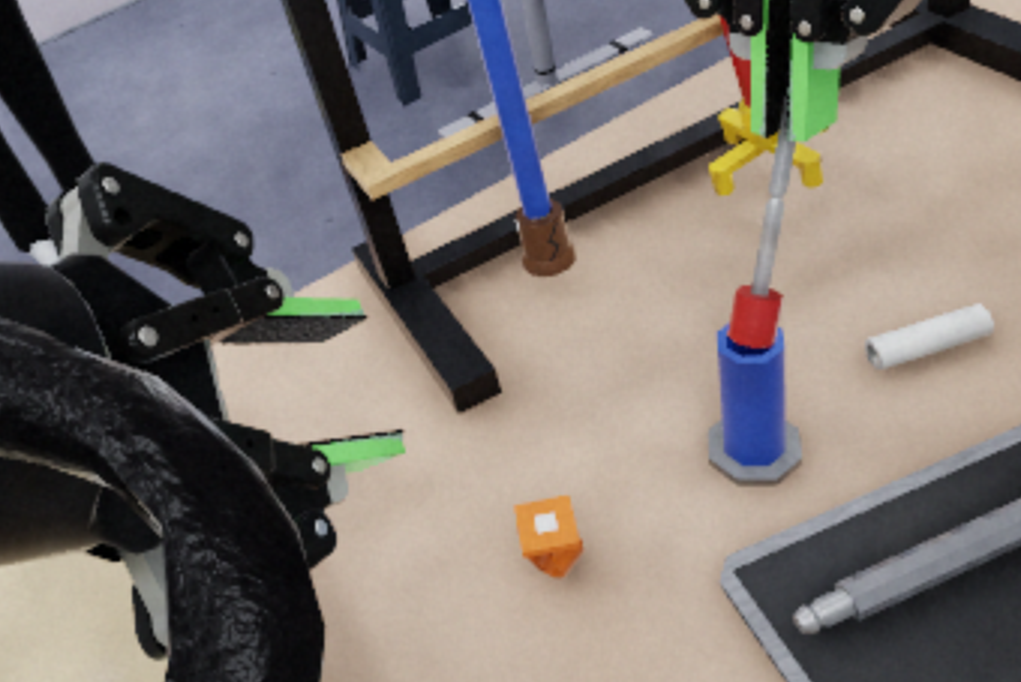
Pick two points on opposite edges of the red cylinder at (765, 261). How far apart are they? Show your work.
Real span ≈ 8.4 cm
Endpoints: (749, 344), (789, 141)
Apparent span = sqrt((789 - 749)^2 + (344 - 141)^2) = 207 px
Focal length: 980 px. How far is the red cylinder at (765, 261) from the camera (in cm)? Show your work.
Distance from the camera = focal length * real span / apparent span = 980 * 8.4 / 207 = 39.8 cm
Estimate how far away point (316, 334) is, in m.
0.35
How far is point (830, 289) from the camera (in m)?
0.59
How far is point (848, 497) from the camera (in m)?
0.49
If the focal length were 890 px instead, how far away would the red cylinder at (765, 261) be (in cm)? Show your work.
Distance from the camera = focal length * real span / apparent span = 890 * 8.4 / 207 = 36.1 cm
